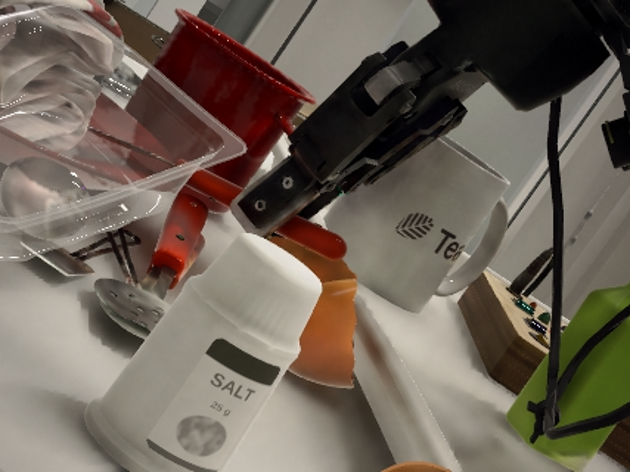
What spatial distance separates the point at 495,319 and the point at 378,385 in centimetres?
30.6

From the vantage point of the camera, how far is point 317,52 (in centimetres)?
217.7

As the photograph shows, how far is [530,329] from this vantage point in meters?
0.93

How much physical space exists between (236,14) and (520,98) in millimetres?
1482

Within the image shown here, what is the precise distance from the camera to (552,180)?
76.2cm

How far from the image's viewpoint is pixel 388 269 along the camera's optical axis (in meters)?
0.90

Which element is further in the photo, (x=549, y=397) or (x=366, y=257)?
(x=366, y=257)

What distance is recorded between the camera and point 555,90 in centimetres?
65.6

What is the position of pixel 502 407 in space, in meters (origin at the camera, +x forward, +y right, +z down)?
(0.826, 0.101, 0.093)

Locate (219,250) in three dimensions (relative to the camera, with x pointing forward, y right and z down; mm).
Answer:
(766, -48, 7)

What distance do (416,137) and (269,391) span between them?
0.28 metres

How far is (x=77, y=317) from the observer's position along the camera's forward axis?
52.4 centimetres

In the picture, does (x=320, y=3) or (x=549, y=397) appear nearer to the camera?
(x=549, y=397)

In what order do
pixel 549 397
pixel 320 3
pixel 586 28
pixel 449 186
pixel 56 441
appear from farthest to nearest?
pixel 320 3 > pixel 449 186 > pixel 549 397 > pixel 586 28 > pixel 56 441

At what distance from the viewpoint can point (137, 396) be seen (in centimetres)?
42.8

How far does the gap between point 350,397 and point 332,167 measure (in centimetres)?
10.1

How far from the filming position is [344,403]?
2.117 ft
